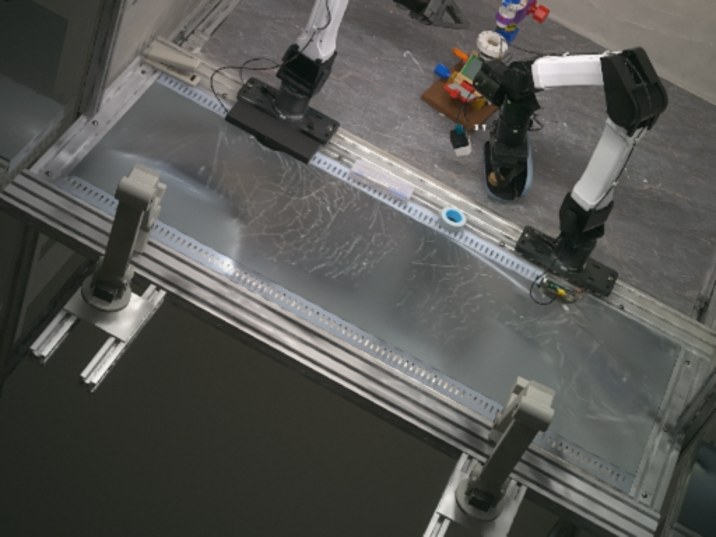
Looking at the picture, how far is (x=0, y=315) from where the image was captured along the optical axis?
2940mm

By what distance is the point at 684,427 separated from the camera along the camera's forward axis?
2.750m

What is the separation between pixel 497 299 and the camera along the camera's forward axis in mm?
2835

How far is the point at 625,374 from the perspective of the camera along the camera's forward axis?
2807mm

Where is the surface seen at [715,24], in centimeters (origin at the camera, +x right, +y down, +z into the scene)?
(79.4, -54.2, 342.2)

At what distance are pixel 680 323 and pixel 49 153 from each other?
1.226 meters

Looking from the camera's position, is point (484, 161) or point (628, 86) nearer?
point (628, 86)

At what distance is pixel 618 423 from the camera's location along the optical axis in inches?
107.01

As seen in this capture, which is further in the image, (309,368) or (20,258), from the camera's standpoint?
(20,258)

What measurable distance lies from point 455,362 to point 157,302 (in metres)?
0.530

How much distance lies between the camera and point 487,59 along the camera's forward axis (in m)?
3.126

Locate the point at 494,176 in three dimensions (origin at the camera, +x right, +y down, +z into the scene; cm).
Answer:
(27.0, -18.1, 304.9)

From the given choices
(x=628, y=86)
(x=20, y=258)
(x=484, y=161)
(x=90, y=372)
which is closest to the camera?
(x=90, y=372)

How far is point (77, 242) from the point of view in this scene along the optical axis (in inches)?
103.28

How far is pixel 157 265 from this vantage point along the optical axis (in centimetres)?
263.7

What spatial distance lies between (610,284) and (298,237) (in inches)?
23.94

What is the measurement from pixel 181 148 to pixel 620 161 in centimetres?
80.2
